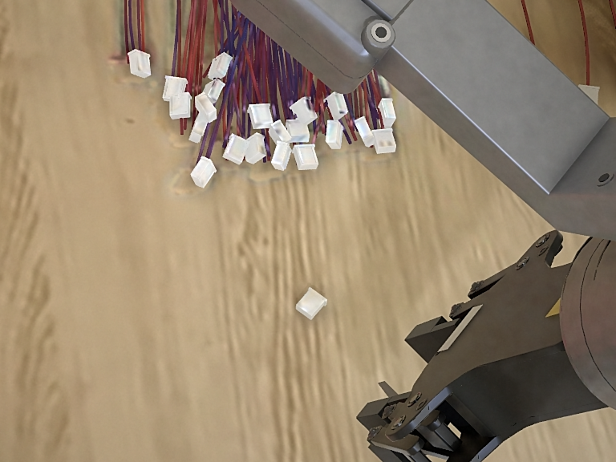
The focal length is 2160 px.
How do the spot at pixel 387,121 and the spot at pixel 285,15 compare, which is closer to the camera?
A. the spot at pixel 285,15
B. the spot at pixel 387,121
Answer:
A.
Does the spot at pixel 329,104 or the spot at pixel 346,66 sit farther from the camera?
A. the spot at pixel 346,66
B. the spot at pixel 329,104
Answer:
B.
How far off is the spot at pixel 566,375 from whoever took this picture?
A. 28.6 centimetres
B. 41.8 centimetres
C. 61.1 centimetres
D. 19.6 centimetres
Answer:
C.
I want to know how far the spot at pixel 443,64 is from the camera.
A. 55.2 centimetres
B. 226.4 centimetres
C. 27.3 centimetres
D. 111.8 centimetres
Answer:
A.
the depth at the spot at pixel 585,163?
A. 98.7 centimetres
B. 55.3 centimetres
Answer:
B.
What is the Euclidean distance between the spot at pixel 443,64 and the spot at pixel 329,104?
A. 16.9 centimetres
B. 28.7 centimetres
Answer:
B.
